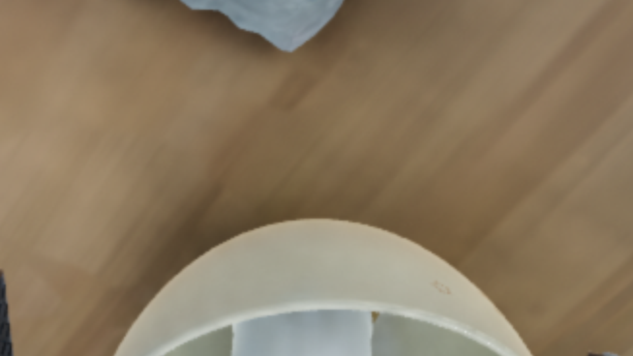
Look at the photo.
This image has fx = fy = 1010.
line length the surface at (542, 144) to the surface at (481, 76) = 3 centimeters
camera-nearest of the surface at (481, 76) and the surface at (403, 273) = the surface at (403, 273)
the surface at (244, 136) depth = 26 centimeters
the surface at (374, 258) to the surface at (481, 227) straight line = 7 centimeters
the surface at (481, 227) observed depth = 28 centimeters
